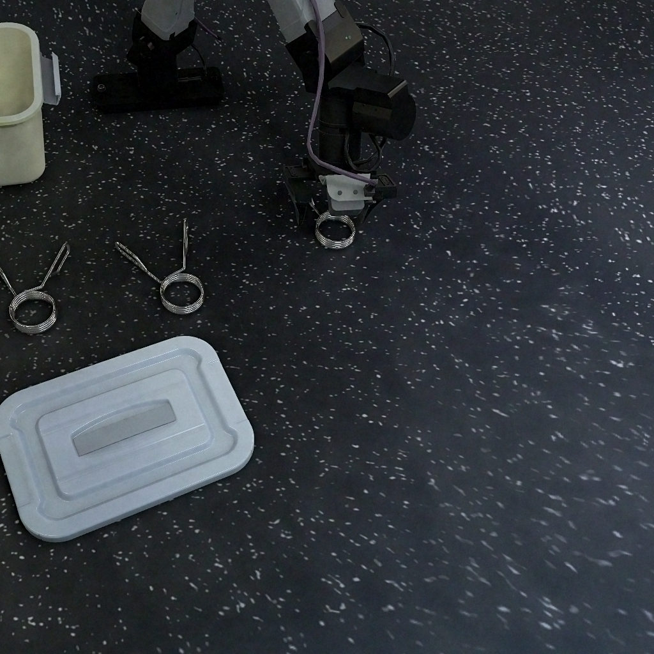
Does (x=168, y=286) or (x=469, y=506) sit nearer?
(x=469, y=506)

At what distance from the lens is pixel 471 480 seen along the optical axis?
104.2cm

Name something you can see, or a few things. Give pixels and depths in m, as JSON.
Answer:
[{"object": "silver spring clip", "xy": [340, 244], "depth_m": 1.209}, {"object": "lid", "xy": [142, 405], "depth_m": 1.046}]

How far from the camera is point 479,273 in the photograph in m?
1.218

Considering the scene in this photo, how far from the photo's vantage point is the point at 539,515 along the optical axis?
102.5 centimetres

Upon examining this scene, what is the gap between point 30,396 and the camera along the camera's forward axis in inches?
40.73

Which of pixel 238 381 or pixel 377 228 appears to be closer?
pixel 238 381

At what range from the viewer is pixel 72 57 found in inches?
54.69

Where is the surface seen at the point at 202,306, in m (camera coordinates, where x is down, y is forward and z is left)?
(-0.028, 1.147, 0.168)

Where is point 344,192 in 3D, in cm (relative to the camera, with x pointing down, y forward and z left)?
(-16.7, 105.7, -2.2)

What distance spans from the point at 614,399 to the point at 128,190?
743 millimetres

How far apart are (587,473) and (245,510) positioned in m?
0.426

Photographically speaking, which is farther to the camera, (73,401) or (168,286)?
(168,286)

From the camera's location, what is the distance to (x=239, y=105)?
136.3 centimetres

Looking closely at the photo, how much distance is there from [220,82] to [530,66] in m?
0.541

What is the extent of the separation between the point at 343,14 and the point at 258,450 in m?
0.539

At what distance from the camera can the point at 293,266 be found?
1197mm

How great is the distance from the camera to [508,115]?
1404 mm
